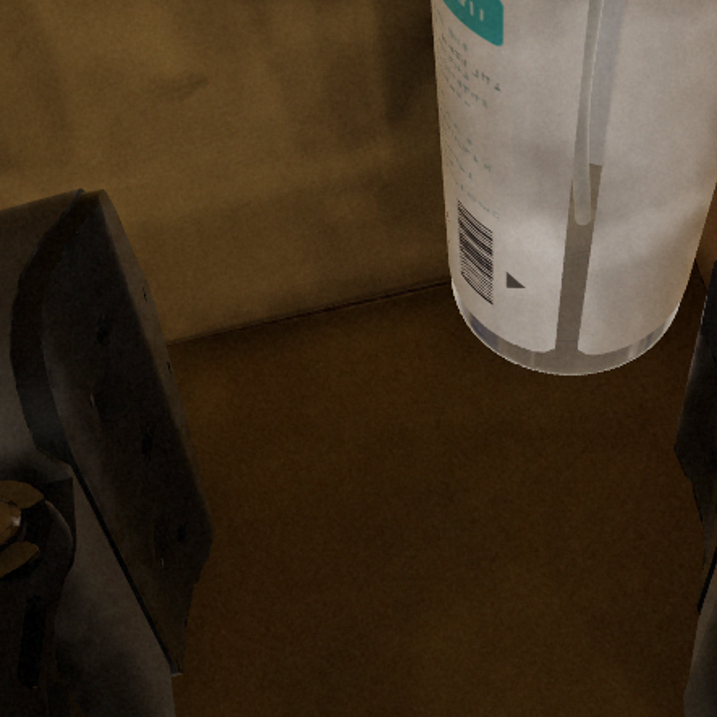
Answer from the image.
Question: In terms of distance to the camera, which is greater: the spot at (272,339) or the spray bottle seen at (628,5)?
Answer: The spot at (272,339).

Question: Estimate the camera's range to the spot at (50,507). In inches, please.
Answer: 3.2 inches.

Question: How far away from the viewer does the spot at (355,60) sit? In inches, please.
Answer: 5.9 inches.

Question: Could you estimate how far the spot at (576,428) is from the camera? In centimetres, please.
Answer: 18.2 centimetres.

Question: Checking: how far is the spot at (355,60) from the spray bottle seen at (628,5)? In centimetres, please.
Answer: 6.1 centimetres.

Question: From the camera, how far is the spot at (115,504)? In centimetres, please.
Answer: 10.5 centimetres.

